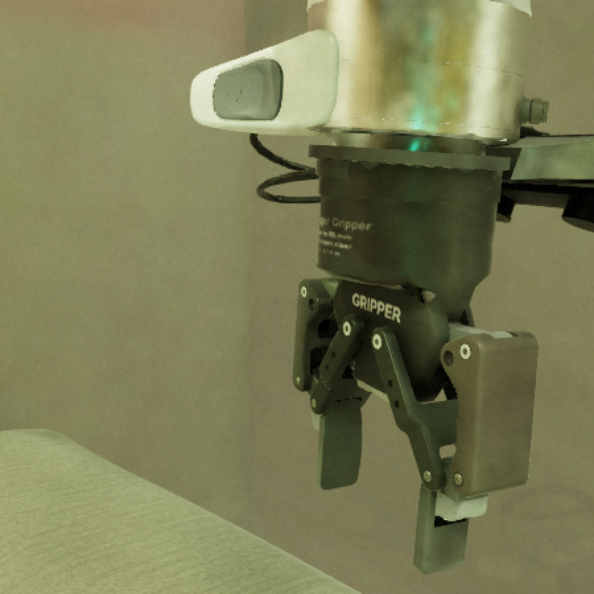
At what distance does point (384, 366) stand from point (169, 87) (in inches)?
38.86

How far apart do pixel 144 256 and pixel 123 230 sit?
0.177ft

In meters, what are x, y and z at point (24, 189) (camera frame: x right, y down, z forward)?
(-0.383, -0.150, 1.043)

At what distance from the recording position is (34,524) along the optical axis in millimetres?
601

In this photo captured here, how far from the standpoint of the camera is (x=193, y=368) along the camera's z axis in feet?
4.05

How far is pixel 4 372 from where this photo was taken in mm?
1034

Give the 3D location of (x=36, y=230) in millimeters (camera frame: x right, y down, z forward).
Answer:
(-372, -94, 1056)

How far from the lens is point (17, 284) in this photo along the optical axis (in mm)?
1041

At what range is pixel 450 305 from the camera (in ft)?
0.93

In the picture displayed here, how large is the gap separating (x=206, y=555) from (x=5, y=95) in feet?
2.43

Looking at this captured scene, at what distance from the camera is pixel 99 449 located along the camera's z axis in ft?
3.71

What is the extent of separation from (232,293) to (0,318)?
1.300 feet

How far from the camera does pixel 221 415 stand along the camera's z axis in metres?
1.28

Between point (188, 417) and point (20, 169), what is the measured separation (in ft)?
1.56

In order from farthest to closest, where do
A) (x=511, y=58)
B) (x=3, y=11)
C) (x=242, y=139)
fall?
(x=242, y=139) > (x=3, y=11) > (x=511, y=58)

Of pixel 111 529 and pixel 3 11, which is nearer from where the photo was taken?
pixel 111 529

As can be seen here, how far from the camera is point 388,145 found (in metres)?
0.28

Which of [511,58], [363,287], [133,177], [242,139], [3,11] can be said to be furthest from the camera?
[242,139]

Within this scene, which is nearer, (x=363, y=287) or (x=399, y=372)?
(x=399, y=372)

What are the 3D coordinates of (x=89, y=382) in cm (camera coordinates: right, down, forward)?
(-31.7, 13.0, 111.6)

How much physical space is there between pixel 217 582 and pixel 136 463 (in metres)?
0.70

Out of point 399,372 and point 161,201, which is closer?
point 399,372

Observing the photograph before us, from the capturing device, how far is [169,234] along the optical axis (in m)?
1.20
